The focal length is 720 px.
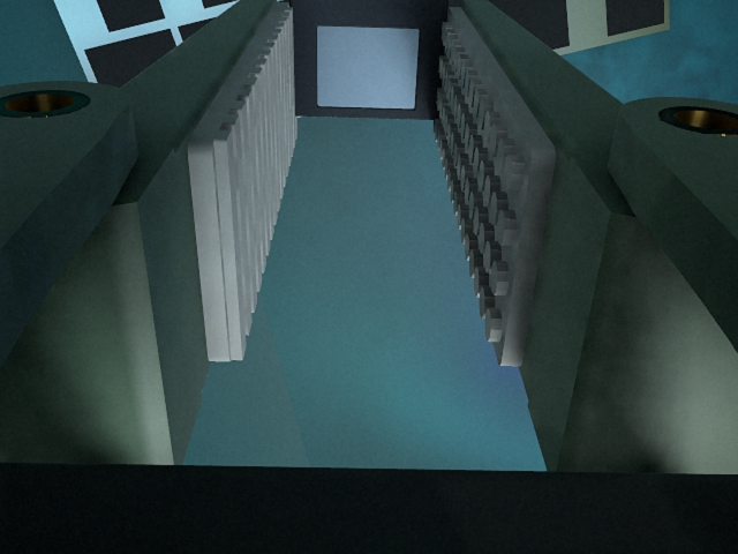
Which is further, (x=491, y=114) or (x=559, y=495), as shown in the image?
(x=491, y=114)

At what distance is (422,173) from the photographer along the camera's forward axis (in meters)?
0.206

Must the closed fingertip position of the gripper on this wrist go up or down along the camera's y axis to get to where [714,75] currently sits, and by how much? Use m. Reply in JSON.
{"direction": "up", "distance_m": 0.022}

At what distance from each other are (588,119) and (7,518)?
0.175 feet

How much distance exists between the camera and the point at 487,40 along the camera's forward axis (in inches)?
3.56

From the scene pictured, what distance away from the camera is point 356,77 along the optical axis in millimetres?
118

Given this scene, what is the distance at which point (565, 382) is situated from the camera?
0.176 feet

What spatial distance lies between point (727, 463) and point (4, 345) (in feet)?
0.163

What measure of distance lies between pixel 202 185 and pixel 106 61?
143mm

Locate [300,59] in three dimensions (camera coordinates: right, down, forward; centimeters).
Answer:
(-1.1, -3.5, 11.6)

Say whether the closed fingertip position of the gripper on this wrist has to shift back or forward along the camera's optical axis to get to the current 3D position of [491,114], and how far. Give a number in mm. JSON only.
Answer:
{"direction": "back", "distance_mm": 48}

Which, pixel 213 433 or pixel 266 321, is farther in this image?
pixel 213 433

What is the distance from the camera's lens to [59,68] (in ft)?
0.610

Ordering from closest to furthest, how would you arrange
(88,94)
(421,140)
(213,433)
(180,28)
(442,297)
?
(88,94)
(180,28)
(421,140)
(442,297)
(213,433)

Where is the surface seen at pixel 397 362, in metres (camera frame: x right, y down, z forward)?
(0.009, 0.029, 0.240)

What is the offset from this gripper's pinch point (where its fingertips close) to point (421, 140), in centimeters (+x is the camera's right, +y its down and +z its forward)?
(1.5, -0.5, 8.3)

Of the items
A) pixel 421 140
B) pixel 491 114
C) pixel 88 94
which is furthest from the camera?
pixel 421 140

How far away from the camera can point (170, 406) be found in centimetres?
5.3

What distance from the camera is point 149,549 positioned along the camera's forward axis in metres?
0.023

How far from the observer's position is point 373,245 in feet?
0.713

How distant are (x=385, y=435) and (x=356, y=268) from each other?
69mm

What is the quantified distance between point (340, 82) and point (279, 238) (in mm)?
101

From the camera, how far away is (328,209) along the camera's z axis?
210mm

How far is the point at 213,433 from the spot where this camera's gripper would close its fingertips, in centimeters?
16.8

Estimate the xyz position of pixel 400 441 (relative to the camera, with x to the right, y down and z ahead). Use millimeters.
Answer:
(11, 59, 259)

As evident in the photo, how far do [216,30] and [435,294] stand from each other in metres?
0.148

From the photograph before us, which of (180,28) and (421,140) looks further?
(421,140)
